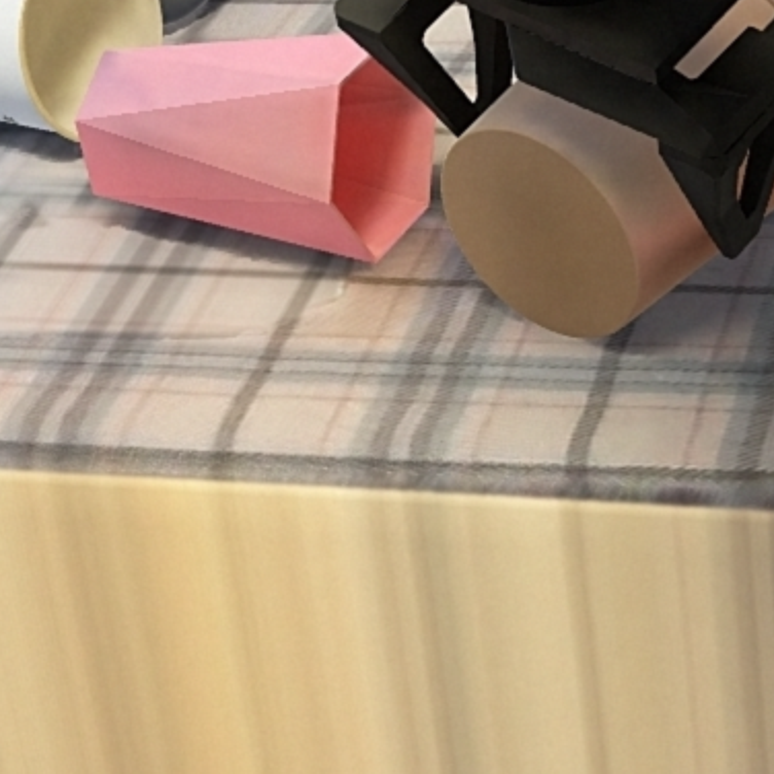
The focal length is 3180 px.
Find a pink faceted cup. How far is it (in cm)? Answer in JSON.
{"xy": [283, 149], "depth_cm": 97.3}
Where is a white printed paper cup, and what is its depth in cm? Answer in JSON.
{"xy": [7, 5], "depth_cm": 105.3}
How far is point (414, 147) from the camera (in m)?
1.021
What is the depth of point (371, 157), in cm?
102.8
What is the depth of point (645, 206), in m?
0.906
